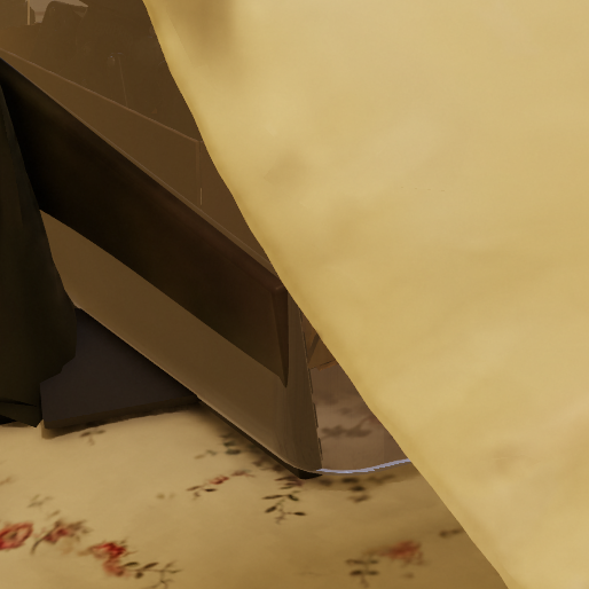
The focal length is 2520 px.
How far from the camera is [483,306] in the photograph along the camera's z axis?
803mm

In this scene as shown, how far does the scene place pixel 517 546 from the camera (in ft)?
2.636

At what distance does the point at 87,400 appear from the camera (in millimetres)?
1183

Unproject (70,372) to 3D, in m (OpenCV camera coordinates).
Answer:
(-0.108, 0.038, 1.211)

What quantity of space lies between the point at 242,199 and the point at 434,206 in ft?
0.210

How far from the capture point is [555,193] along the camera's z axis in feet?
2.639

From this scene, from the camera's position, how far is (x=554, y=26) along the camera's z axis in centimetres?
81.7

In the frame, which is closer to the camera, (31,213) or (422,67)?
(422,67)

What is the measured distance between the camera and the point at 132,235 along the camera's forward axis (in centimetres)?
118.3

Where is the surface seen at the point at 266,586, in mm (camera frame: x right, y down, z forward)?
(-12, 120, 1032)

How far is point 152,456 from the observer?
114.1cm

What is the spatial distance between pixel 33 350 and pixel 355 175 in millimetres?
435

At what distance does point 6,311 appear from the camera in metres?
1.216

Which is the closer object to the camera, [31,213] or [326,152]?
[326,152]

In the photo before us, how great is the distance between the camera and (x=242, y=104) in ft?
2.675

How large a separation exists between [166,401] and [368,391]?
1.228 feet

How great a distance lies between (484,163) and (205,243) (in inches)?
12.56

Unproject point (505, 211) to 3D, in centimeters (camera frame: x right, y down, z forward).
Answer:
(6.7, -2.6, 80.3)

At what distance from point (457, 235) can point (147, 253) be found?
39.3cm
